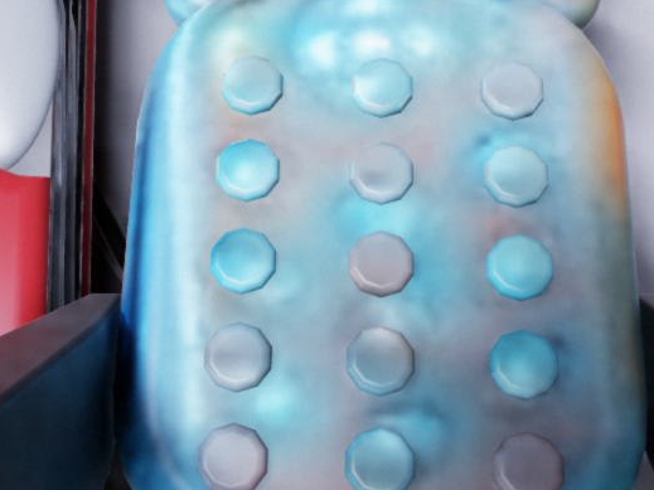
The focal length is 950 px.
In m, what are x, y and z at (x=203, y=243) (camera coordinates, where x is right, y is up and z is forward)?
(-0.015, 0.000, 0.112)

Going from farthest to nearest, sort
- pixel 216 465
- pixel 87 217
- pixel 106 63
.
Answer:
pixel 106 63, pixel 87 217, pixel 216 465

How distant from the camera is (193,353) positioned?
0.108 m

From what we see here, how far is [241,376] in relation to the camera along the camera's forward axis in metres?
0.106

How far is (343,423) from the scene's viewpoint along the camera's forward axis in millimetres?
106

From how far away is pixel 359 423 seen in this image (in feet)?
0.347

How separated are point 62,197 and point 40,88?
0.016 meters

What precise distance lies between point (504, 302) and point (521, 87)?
27mm

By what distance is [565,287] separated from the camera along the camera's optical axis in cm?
11.1

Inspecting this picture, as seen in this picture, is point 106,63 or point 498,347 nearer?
point 498,347

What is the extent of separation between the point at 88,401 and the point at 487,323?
0.045 m

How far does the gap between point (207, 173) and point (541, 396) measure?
4.6 centimetres

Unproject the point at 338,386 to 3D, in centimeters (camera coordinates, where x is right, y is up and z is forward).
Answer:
(0.1, -1.6, 10.7)

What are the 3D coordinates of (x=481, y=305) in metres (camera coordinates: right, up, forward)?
(0.018, -0.007, 0.110)

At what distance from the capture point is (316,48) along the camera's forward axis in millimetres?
120

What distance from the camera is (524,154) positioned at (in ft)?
0.374

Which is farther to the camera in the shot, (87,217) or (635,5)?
(635,5)

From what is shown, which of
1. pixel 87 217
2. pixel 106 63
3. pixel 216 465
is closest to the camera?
pixel 216 465

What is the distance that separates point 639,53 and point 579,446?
0.282ft

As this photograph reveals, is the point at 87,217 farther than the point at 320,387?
Yes

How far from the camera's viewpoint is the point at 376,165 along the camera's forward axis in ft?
0.372

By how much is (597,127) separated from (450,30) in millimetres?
22

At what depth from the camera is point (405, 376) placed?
0.106 meters
